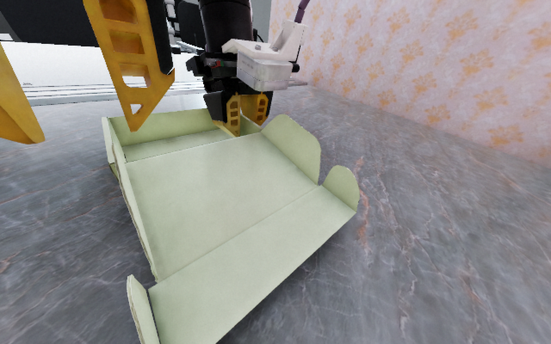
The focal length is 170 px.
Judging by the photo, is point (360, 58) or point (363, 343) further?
point (360, 58)

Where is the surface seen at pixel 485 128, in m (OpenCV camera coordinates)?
(0.533, -0.110, 0.426)

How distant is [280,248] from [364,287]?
76 millimetres

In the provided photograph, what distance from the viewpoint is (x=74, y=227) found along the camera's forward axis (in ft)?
0.432

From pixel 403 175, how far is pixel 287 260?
245 millimetres

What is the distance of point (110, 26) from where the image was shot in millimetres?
63

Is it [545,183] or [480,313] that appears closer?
[480,313]

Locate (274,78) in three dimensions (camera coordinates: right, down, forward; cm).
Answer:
(-0.1, -8.6, 15.4)

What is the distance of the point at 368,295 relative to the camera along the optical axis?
0.124 m

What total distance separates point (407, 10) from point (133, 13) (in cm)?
67.2

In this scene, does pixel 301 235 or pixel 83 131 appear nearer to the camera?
pixel 301 235

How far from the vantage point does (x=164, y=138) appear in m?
0.238

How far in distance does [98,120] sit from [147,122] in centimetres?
11.5

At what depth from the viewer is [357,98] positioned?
0.614 m

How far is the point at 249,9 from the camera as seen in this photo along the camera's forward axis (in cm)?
19.0

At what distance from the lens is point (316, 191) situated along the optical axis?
0.521 feet

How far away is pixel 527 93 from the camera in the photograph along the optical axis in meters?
0.368

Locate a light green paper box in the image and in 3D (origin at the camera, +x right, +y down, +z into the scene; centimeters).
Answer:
[217, 199], at (-4.5, 2.2, 13.1)
